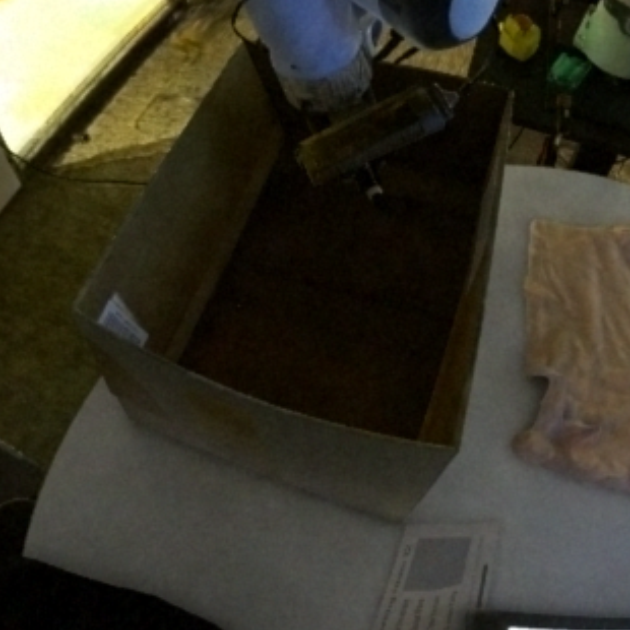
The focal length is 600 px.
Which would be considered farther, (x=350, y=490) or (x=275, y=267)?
(x=275, y=267)

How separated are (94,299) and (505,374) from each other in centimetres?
52.5

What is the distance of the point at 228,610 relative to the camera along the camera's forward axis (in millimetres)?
632

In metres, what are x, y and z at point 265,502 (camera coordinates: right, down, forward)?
(-0.057, 0.226, 0.697)

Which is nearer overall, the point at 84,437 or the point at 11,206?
the point at 84,437

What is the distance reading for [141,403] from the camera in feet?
2.081

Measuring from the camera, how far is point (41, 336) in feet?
5.313

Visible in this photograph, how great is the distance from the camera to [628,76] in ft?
3.140

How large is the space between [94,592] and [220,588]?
0.146 meters

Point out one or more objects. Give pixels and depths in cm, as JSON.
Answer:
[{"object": "printed paper card", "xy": [452, 561], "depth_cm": 65.5}, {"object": "pink cloth", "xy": [606, 326], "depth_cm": 79.8}]

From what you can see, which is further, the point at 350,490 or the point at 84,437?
the point at 84,437

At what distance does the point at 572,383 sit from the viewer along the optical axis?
754mm

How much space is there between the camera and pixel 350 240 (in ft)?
2.844

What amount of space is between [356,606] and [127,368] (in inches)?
14.63

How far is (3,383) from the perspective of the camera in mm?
1543

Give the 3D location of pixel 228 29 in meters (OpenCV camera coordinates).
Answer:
(-0.358, -1.216, 2.342)

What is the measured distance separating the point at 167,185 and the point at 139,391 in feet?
0.727

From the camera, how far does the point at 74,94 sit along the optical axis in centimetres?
202.7
